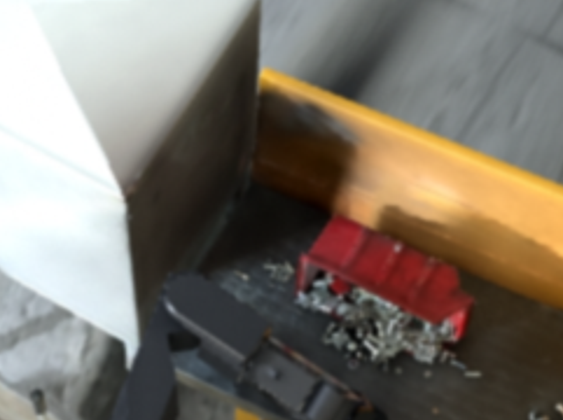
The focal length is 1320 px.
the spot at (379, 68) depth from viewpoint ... 4.04 metres.
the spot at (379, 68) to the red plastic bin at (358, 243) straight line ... 1.78 metres.
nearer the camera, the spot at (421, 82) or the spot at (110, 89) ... The spot at (110, 89).
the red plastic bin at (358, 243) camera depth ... 2.34 metres.
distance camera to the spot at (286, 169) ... 2.48 metres.
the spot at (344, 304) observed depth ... 2.38 metres.
